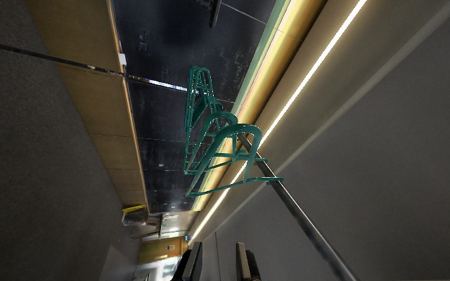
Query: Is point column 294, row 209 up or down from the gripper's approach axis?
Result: Down.
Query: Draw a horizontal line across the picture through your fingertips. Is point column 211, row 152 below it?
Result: No.
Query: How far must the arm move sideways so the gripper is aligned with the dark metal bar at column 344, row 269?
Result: Right 176 millimeters.
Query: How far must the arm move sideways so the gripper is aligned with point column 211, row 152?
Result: Left 9 millimeters.
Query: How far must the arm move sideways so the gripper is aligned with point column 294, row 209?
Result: Right 147 millimeters.
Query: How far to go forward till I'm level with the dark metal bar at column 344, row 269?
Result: About 86 millimeters.
